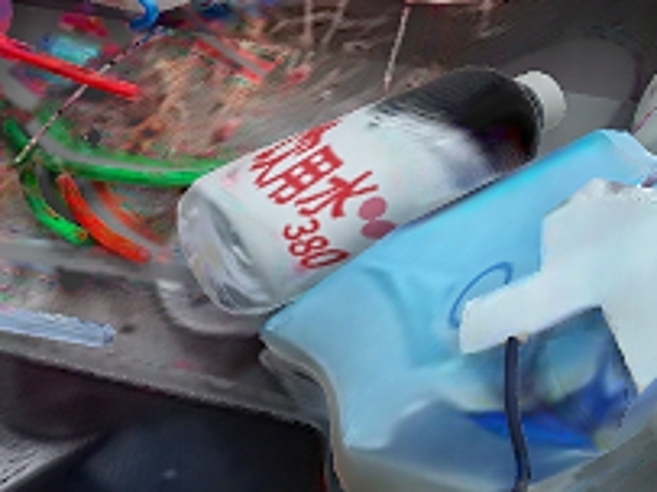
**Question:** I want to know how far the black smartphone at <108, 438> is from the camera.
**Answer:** Estimated at 35.8 cm.

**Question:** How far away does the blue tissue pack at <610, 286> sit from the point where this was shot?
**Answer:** It's about 36.8 cm away.

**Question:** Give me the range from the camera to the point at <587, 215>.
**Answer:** Somewhere near 36.2 cm.

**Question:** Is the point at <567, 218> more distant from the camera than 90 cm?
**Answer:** nope

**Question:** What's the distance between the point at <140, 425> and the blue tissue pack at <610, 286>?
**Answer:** The distance is about 16.4 cm.

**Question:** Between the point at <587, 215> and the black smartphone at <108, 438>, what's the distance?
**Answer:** Somewhere around 17.6 cm.

